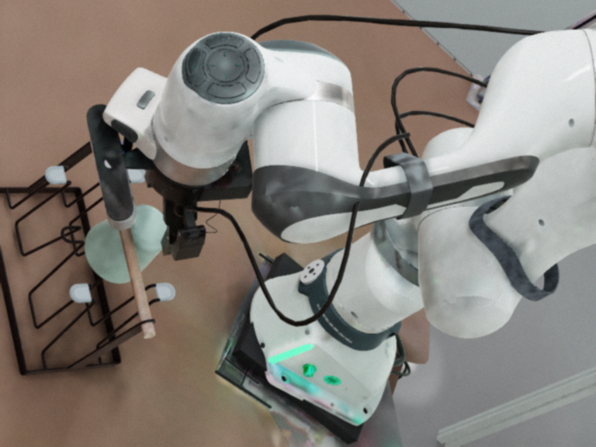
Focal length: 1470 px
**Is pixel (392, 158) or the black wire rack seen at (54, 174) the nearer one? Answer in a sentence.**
Pixel (392, 158) is nearer.

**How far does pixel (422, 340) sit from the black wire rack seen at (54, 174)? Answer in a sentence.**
They're about 0.69 meters apart.

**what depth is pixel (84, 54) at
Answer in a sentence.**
I'd estimate 1.90 meters.

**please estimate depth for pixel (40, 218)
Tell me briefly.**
Depth: 1.76 meters.

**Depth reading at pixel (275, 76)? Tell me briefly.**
1.29 meters.

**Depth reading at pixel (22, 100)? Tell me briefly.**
About 1.81 meters from the camera.

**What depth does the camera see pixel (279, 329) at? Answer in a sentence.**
It's roughly 1.84 meters from the lens.

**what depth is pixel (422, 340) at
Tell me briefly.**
Around 2.08 meters.

